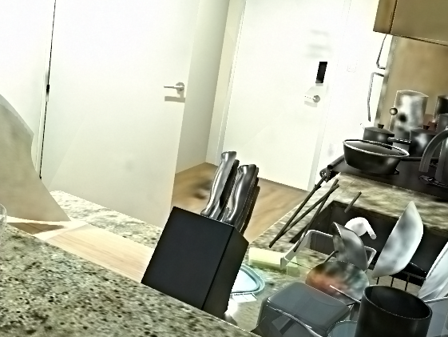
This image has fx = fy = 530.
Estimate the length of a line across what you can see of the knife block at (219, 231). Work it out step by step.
Physical span ≈ 16.3 cm
Edges: (171, 210), (248, 244)
Span in the image = √((248 − 171)² + (244 − 210)²) = 84 px
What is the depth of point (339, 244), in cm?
120.3
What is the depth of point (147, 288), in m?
0.896
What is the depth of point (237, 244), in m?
0.973
